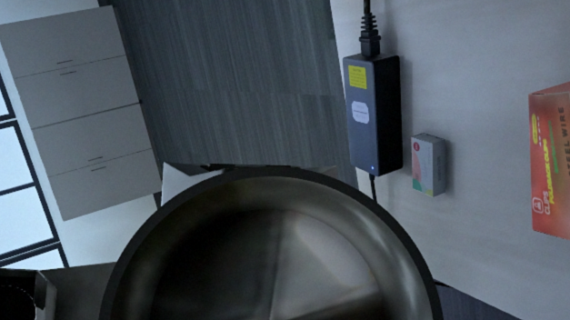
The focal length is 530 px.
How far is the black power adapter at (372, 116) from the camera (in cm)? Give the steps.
Physical size ≈ 16.6 cm
Edge pixels: (369, 12), (375, 178)
Size in the image = √((375 - 369)² + (178 - 12)²) = 166 px
Distance from the camera = focal length · physical size / size in the image = 530 · 16.6 / 166 = 53.0 cm
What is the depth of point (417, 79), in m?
0.513
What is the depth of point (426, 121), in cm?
52.1
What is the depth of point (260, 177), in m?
0.115
